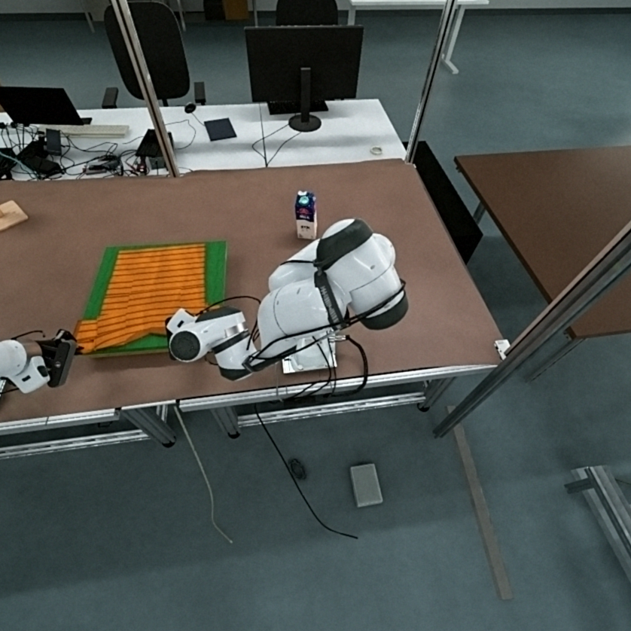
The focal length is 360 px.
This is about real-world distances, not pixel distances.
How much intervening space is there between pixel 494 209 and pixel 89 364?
5.905 feet

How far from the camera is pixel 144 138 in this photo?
180.4 cm

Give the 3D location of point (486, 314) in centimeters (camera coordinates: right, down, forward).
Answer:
(63.9, -0.8, 134.5)

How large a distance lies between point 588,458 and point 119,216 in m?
2.503

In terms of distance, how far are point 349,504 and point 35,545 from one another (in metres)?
1.316

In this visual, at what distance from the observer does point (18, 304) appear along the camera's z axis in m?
1.298

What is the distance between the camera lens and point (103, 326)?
45.98 inches

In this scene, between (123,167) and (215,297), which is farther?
(123,167)

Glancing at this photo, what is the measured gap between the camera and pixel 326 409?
172.1 centimetres

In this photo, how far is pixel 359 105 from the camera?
2230mm

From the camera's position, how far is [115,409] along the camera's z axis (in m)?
1.113

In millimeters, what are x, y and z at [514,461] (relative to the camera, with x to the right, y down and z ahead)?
(965, 703, 1782)

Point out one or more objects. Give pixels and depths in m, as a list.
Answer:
- board (214, 286): 1.279 m
- wooden cup rack (4, 219): 1.523 m
- floor duct (474, 492): 1.691 m

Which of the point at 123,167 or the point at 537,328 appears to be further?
the point at 123,167

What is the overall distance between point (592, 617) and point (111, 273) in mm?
2266

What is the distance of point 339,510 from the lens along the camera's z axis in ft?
5.397

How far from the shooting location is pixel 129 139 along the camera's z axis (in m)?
1.923

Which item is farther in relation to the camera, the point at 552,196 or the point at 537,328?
the point at 552,196
